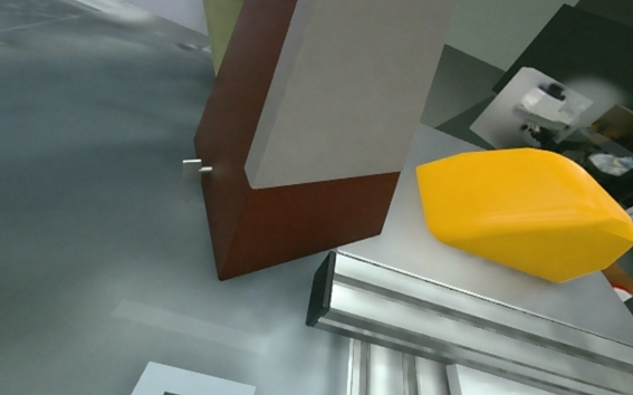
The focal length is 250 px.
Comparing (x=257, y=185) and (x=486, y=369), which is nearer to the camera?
(x=257, y=185)

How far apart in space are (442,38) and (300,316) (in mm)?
154

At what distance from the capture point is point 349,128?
111 mm

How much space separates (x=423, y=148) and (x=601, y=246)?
0.577 feet

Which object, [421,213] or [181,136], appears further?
[421,213]

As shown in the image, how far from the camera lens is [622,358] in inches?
6.14

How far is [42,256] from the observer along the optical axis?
12.9 cm

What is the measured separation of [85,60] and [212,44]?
4.47 inches

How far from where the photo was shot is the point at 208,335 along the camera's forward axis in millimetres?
130

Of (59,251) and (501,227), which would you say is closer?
(59,251)

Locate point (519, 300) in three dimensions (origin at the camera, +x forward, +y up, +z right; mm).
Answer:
(200, -78, 160)

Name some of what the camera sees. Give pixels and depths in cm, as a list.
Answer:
- yellow-orange block (579, 223): 17.6 cm
- dark reddish-brown block (295, 104): 9.1 cm

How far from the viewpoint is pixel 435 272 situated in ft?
0.629

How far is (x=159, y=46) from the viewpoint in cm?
27.0

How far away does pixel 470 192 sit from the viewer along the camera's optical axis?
217mm

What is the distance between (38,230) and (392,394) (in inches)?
7.73

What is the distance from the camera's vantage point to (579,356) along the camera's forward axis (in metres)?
0.158

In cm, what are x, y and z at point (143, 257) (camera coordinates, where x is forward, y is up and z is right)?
(14.1, -2.9, -8.9)
